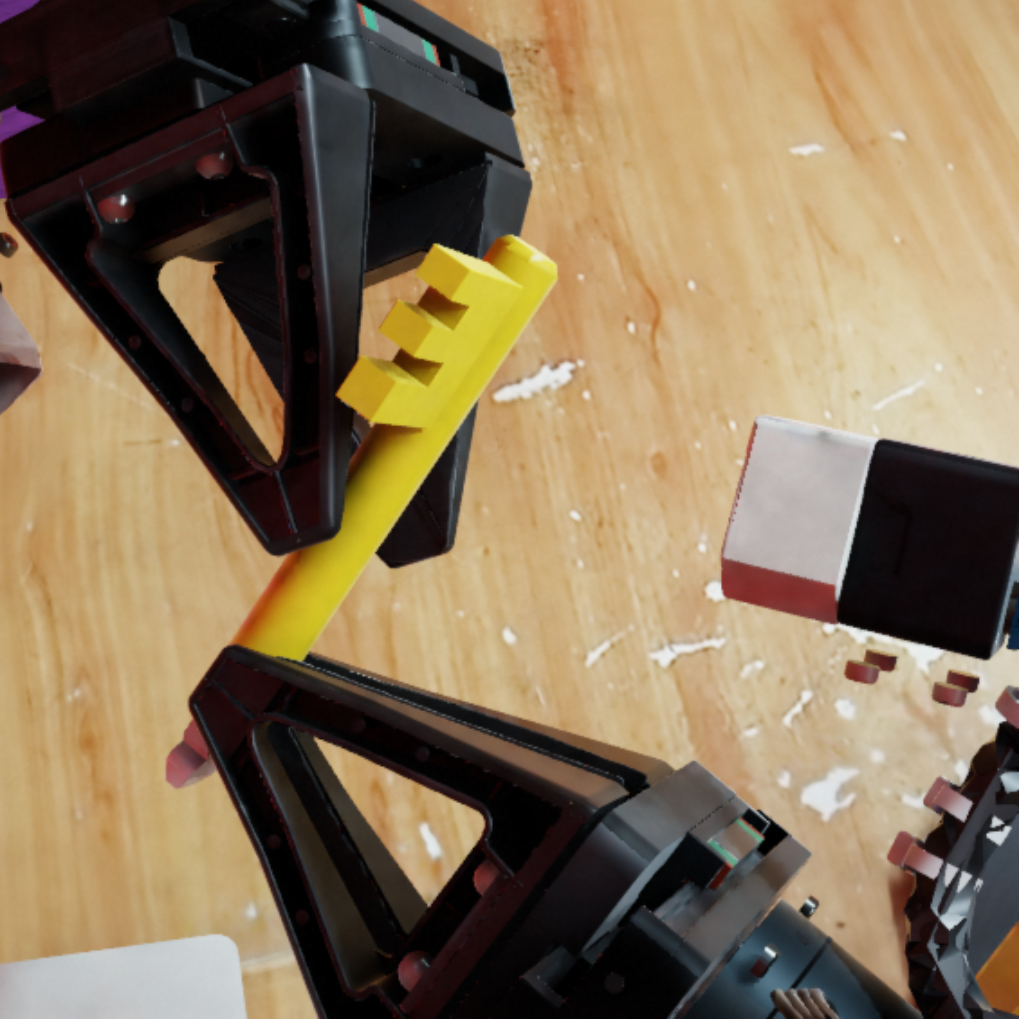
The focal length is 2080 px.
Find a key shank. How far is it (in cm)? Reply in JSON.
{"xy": [482, 309], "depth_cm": 34.9}
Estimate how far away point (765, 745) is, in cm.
59.2
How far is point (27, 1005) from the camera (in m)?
0.456
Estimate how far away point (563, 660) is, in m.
0.604
